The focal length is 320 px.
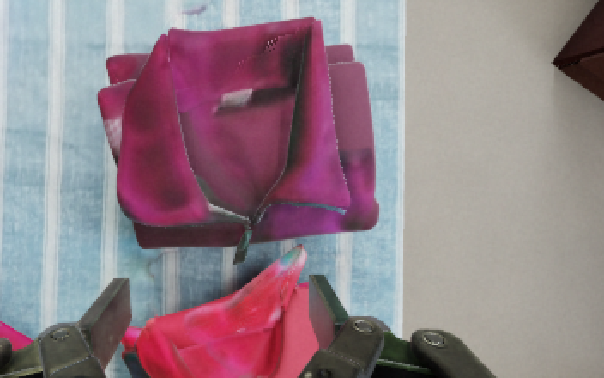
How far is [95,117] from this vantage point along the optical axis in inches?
14.33

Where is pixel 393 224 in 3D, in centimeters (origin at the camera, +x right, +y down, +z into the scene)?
(10.8, 4.1, 46.3)

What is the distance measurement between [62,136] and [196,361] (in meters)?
0.321

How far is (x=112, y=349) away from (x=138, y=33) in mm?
390

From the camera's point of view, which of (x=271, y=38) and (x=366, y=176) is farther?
(x=366, y=176)

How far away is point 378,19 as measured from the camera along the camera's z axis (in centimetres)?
43.7

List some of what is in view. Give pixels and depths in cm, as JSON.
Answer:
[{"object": "folded maroon jacket", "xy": [266, 117], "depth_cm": 28.8}]

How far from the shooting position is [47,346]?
8.6 centimetres

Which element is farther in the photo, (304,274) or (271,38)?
(304,274)

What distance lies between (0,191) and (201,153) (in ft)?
0.997

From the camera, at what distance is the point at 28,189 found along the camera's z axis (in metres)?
0.351

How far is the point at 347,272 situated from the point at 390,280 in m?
0.057

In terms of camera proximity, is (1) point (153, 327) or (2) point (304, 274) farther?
(2) point (304, 274)

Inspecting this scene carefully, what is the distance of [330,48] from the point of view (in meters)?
0.335

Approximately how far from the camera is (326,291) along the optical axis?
0.137m

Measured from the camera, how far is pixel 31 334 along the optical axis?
37.0 centimetres

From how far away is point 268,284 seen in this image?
0.375m

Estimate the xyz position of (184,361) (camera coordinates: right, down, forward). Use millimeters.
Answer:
(-140, 193, 364)
